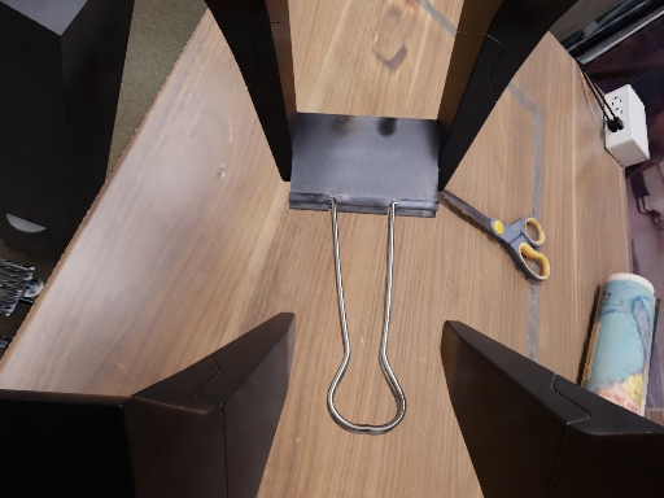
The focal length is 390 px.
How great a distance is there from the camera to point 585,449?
53 mm

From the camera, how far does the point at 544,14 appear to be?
0.101m

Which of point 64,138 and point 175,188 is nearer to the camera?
point 175,188

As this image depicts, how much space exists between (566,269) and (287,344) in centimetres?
56.9

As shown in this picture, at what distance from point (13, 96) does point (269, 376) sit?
0.406 metres

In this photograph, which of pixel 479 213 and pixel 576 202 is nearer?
pixel 479 213

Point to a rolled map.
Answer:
(621, 293)

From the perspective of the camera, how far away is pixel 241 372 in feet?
0.225

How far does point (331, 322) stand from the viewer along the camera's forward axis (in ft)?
1.061

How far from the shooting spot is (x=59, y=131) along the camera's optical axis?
37.8 cm

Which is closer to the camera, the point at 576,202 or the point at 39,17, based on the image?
the point at 39,17

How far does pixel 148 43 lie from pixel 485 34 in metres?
1.385

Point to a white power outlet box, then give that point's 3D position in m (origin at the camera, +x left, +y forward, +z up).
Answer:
(625,147), at (-0.532, 0.706, 0.185)

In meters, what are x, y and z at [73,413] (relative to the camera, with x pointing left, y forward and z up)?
(0.024, 0.036, -0.015)

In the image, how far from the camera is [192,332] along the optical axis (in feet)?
0.863

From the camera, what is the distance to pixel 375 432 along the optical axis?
99 mm

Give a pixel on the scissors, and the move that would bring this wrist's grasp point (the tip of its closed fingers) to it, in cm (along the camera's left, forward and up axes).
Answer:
[512, 237], offset (-20.9, 36.2, 3.8)

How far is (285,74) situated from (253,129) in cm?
20.8

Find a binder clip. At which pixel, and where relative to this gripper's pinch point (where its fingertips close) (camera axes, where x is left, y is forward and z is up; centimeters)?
[357, 145], offset (0.2, 2.4, 6.0)

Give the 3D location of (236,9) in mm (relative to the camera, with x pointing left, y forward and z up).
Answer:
(26, 106, 65)

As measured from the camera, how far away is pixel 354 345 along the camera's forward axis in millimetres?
331
